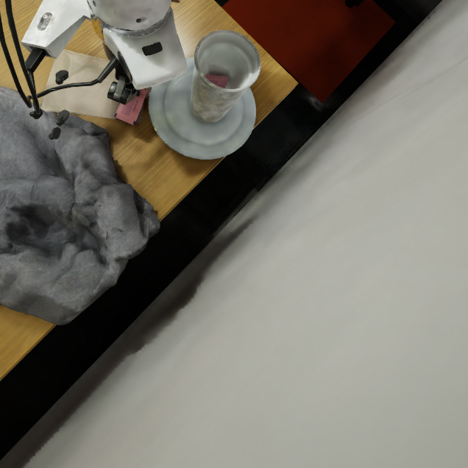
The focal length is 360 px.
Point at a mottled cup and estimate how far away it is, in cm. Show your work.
Location: (241, 59)
Opposite edges: (193, 74), (256, 79)
Size in the image = sqrt((256 - 193)**2 + (79 - 74)**2) = 63 px
Physical size ~ 8.6 cm
Distance from the camera = focal length * physical size / size in the image = 360 * 8.6 / 63 = 49.1 cm
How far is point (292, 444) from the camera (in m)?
0.203
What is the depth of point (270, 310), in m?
0.382
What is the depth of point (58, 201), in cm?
49.7
